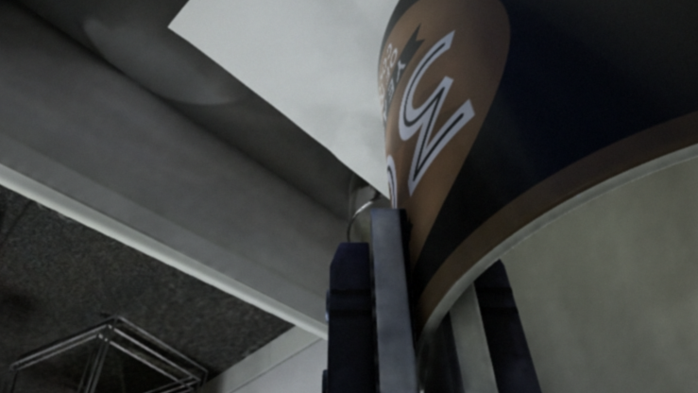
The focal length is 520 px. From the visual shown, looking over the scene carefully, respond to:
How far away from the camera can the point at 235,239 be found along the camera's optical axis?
15.83 inches

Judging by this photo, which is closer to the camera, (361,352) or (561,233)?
(361,352)

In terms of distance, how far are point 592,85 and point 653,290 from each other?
0.088 meters

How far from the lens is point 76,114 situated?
0.355m

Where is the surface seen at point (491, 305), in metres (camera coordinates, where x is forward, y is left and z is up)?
(0.079, -0.022, -0.017)

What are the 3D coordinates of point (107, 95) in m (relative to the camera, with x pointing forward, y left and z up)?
(0.387, 0.180, 0.075)

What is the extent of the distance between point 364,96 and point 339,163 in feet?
0.929

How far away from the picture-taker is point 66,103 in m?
0.354

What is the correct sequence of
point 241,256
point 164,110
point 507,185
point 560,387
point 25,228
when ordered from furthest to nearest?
point 25,228, point 164,110, point 241,256, point 560,387, point 507,185

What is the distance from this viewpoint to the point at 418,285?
3.03 inches

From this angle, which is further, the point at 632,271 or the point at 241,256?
the point at 241,256

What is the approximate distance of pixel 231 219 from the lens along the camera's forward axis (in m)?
0.412

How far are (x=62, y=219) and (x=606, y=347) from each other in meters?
1.615

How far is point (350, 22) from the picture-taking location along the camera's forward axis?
0.183 metres

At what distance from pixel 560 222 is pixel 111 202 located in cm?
28.3

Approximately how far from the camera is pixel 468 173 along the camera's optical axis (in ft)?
0.239

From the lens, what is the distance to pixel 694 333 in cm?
11.9

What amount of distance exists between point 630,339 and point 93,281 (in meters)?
1.810

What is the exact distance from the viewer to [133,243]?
13.64 inches

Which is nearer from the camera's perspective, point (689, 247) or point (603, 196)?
point (689, 247)

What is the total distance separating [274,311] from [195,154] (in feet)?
0.467

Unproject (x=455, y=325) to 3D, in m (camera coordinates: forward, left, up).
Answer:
(0.072, -0.015, -0.018)

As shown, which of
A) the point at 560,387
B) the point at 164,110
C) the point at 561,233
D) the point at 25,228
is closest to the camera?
the point at 560,387
